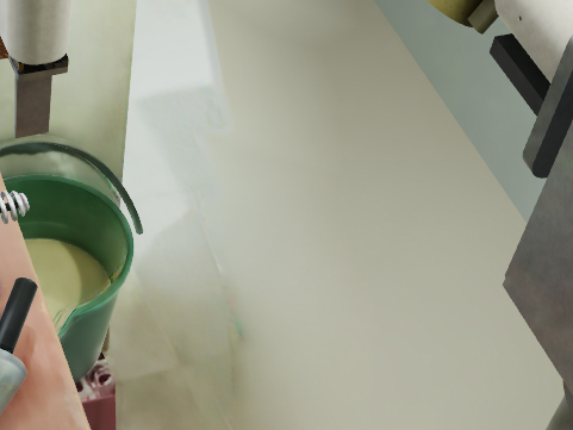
**depth from camera for point [536, 155]**
1.00 meters

**please estimate depth for point [72, 306]**
2.04 meters

**I'm wondering how far point [73, 346] is from point [72, 306].**
0.09 meters

**When you look at this picture and think about how far things are from the camera, which would you say is nearer, point [5, 142] or point [17, 388]?**
point [17, 388]

**Compute the depth difference, point [73, 346] minus point [528, 33].**
0.95 meters

**Between point [528, 33] and point [5, 142], how far is it?**
1.16 meters

